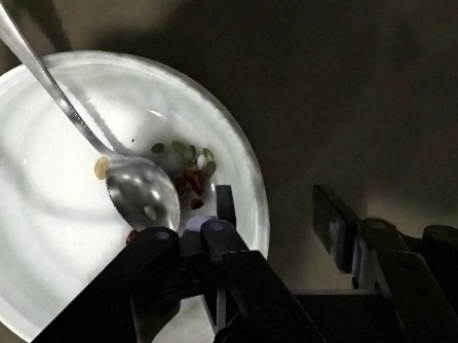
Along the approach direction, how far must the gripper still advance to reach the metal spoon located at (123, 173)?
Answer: about 4.5 centimeters
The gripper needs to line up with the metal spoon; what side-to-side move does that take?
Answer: 7.9 centimeters left
